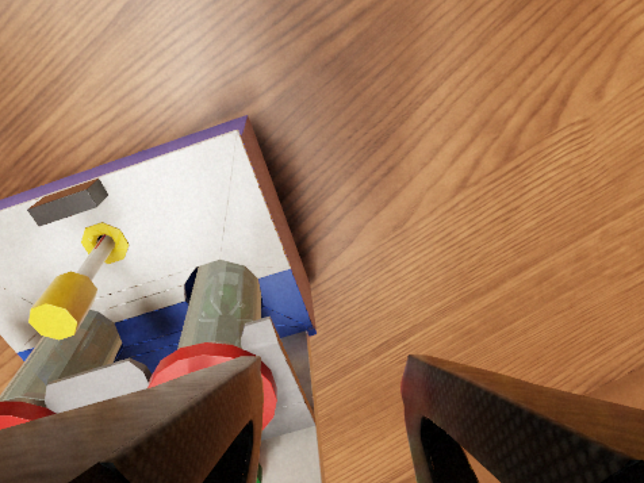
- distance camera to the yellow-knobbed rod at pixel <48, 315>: 6.4 in.
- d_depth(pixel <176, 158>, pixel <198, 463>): 6.4 in.
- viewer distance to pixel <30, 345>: 9.6 in.
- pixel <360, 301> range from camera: 12.9 in.
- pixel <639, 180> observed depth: 12.1 in.
